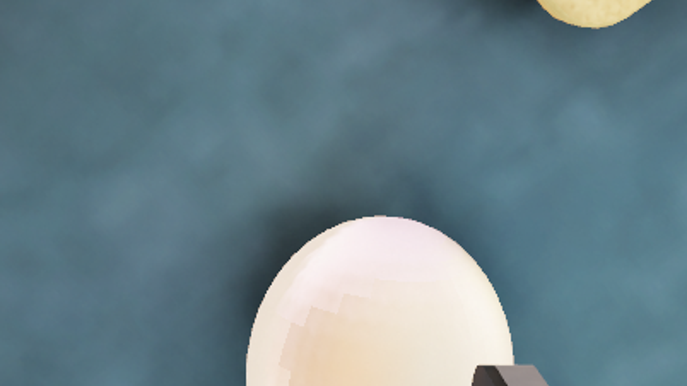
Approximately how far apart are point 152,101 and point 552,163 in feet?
0.271

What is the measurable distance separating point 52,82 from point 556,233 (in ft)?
0.354

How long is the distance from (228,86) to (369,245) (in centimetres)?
4.8

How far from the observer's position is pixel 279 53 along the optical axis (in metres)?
0.230

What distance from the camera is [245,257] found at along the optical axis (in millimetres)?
239

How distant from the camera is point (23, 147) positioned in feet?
0.749

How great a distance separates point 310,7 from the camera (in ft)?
0.752

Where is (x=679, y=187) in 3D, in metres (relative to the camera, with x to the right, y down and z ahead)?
(0.069, -0.001, 0.247)

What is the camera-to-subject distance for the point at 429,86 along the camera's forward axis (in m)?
0.236

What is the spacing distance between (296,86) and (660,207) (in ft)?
0.264

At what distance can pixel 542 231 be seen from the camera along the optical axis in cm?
24.6

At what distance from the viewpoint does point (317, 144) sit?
236 mm

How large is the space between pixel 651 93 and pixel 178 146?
0.317ft

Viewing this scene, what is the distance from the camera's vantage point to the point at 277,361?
205 mm

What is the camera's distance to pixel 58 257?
234 mm

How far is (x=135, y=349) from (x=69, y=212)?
3.2 centimetres

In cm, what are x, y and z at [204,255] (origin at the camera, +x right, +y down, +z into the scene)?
(-2.9, 1.3, 23.8)

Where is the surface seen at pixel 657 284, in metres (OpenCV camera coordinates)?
(0.066, 0.019, 0.252)
